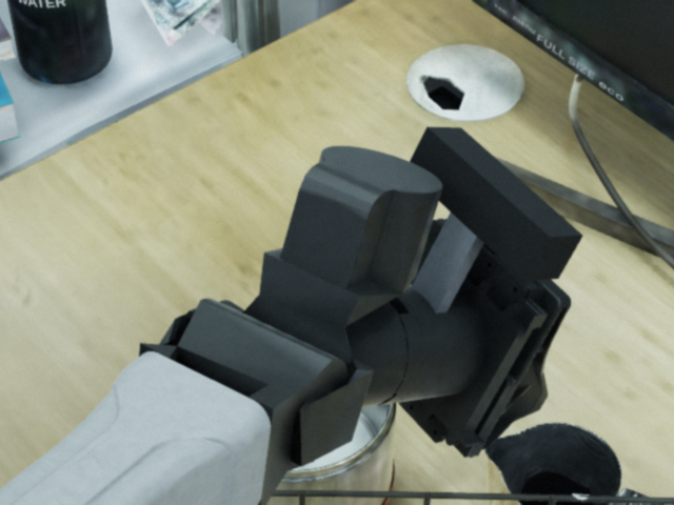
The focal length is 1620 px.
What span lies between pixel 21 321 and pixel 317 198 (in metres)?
0.45

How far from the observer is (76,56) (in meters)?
1.32

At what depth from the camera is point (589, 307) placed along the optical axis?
1.10 meters

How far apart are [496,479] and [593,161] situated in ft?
1.09

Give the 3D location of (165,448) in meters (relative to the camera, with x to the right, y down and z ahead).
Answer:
(-0.065, 0.075, 0.615)

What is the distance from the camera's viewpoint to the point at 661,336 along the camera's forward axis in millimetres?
1081

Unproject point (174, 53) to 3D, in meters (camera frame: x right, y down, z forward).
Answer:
(-0.138, -0.170, 1.377)

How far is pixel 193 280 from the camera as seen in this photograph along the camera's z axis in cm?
112.0

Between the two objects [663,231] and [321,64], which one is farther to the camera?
[321,64]

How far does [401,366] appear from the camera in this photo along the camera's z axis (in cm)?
75.4

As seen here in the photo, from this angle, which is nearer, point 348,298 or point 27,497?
point 27,497

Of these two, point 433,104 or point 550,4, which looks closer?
point 550,4

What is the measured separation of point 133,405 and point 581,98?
2.304 feet

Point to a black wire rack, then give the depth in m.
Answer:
[475,497], 0.857 m

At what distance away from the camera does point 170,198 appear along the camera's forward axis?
1.18 metres

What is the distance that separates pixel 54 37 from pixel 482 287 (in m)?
0.62

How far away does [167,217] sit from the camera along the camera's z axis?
1.16 meters

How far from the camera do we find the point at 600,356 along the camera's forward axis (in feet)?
3.51
